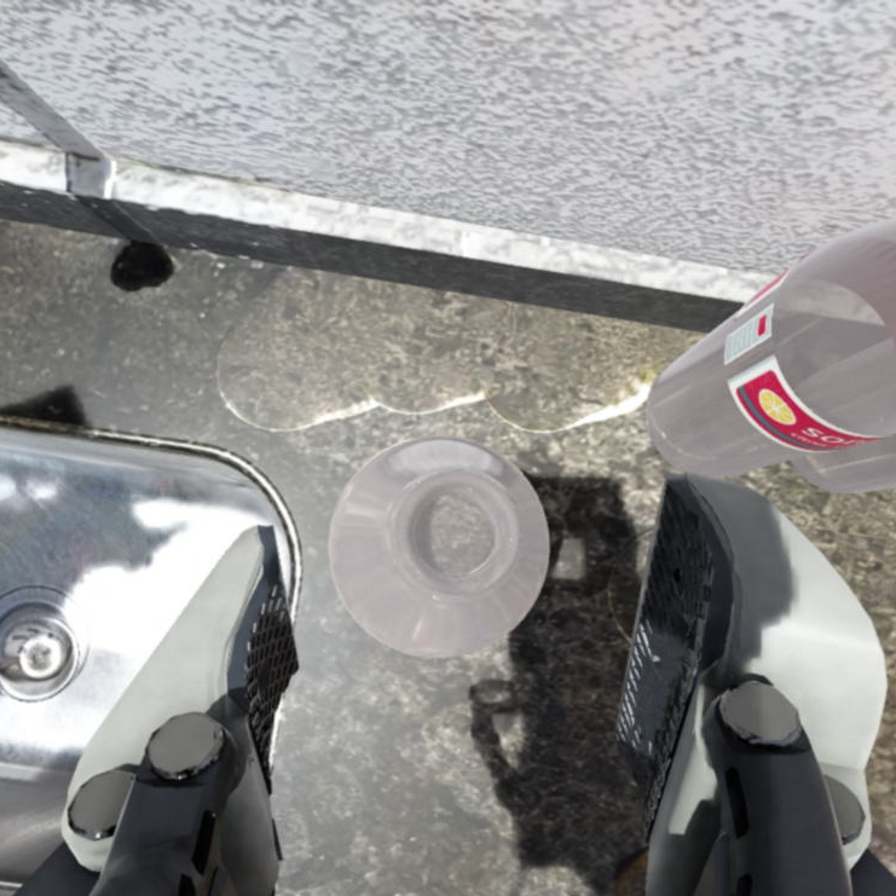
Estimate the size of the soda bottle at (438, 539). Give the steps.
True size: about 7.4 cm
Endpoints: (438, 435), (438, 657)
Size in the image = 657 - 435 = 222 px
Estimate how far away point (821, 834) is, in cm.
6.7
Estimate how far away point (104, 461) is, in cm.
57.3
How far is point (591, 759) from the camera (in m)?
0.461
